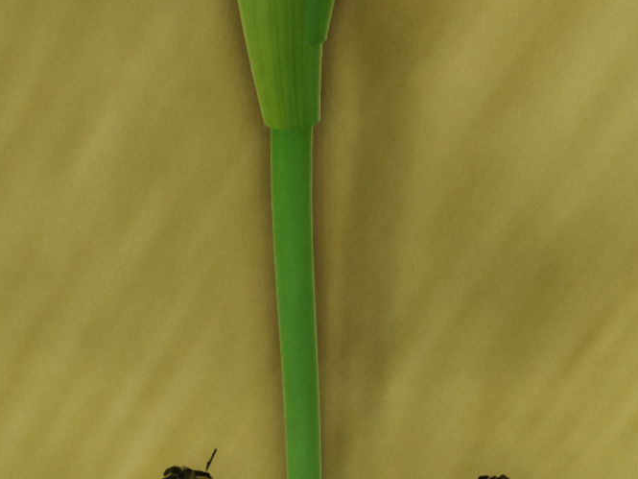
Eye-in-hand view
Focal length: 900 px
closest to lens, the spot at [305, 30] or the spot at [82, 376]: the spot at [305, 30]
line length the spot at [82, 376] to the spot at [589, 475]: 0.08 meters
straight-line distance the spot at [604, 36] to the spot at [404, 142]: 0.03 meters
